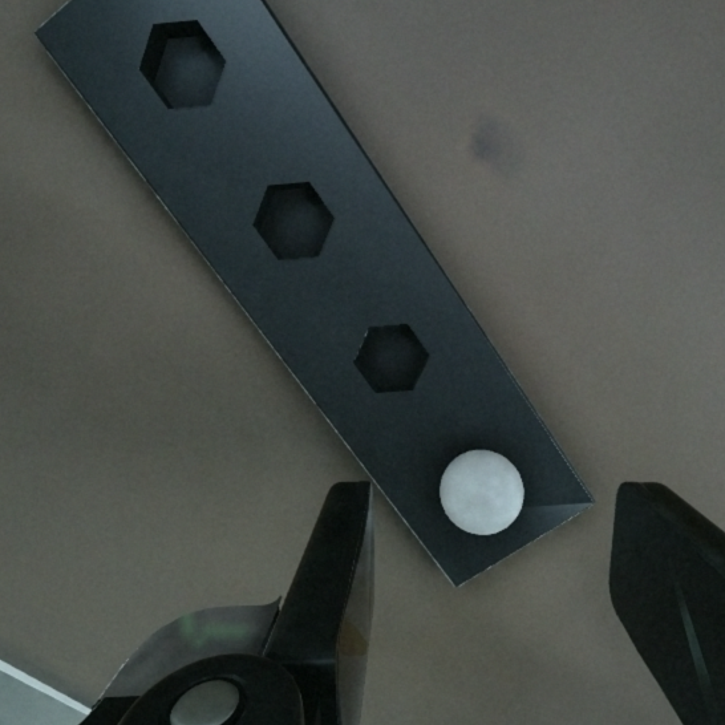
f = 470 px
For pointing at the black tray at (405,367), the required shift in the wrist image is up.
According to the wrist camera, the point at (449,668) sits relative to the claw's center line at 7.3cm down.
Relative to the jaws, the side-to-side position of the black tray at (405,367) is 1.5cm to the left.
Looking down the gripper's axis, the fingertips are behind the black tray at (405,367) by 4.6cm.
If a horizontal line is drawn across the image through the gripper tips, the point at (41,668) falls below it.
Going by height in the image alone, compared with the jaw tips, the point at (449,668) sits lower.
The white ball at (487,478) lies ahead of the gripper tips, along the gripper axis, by 2.7cm.
